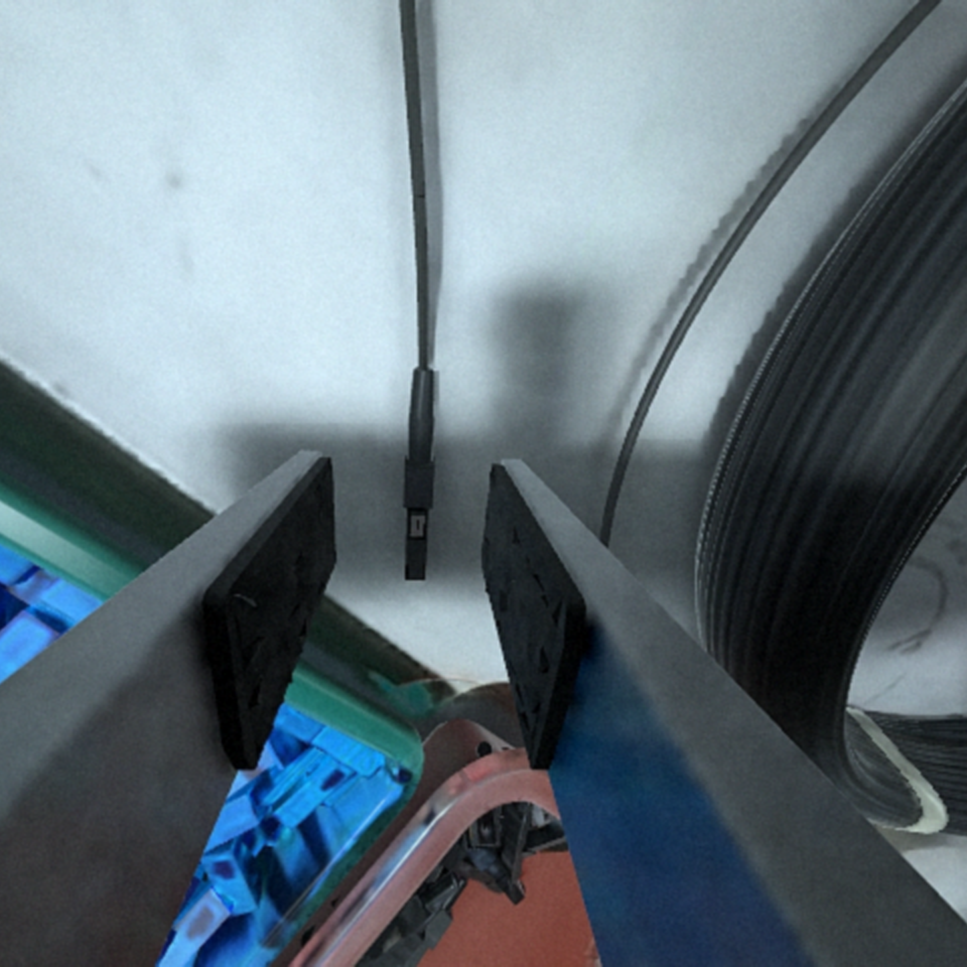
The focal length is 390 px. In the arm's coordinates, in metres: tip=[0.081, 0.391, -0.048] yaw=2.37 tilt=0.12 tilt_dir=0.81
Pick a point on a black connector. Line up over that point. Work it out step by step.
Black connector: at (413, 550)
Where the gripper would land: (413, 469)
Offset right in the image ≈ 0.001 m
Offset up in the image ≈ -0.027 m
Image right, in the arm's axes = (cos(yaw), sin(yaw)) = (cos(2.37), sin(2.37)) = (-0.717, 0.697)
Image up, in the arm's axes = (-sin(yaw), cos(yaw)) = (-0.697, -0.717)
Move = offset right × image right + offset up × image up = 0.001 × (-0.717, 0.697) + (-0.027) × (-0.697, -0.717) = (0.018, 0.020) m
Target = tip + move = (0.081, 0.391) + (0.018, 0.020) = (0.099, 0.411) m
Distance to move = √(0.018² + 0.020²) = 0.027 m
Lined up before the move (within 0.02 m)? 0.027 ≥ 0.02, so no
